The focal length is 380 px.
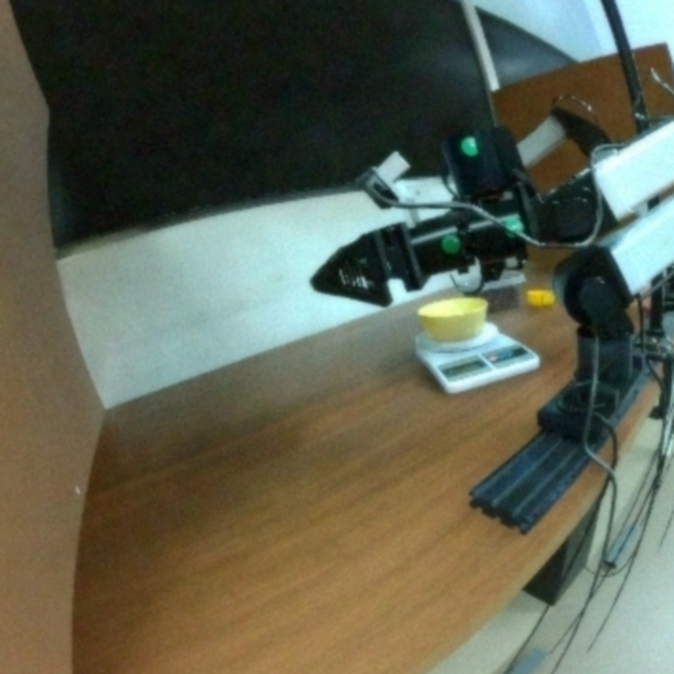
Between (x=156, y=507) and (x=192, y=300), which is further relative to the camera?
(x=192, y=300)

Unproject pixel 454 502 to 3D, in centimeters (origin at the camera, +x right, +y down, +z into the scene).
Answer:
(10.0, 14.5, 29.4)

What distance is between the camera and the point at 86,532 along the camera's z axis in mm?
332

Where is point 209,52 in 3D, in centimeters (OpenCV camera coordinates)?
(-37.3, -78.4, 79.4)

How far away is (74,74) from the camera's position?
2.074 ft

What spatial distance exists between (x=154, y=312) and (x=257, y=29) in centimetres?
87.0

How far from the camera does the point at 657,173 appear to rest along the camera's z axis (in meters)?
0.232

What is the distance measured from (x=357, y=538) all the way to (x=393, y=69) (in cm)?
138.4

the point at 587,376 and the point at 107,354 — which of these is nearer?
the point at 587,376

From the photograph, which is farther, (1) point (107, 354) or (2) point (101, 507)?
(1) point (107, 354)

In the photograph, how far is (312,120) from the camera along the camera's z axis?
977 mm

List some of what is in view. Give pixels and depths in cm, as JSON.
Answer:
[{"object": "white scale", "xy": [473, 359], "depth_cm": 53.4}, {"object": "pale yellow bowl", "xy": [462, 327], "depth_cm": 56.1}]

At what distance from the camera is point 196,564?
0.911 ft

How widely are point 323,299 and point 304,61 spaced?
0.743 metres

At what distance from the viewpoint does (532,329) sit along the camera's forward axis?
25.88 inches

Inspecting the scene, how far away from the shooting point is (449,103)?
4.008 feet

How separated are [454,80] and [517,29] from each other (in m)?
0.843

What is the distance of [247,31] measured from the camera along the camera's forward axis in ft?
2.717
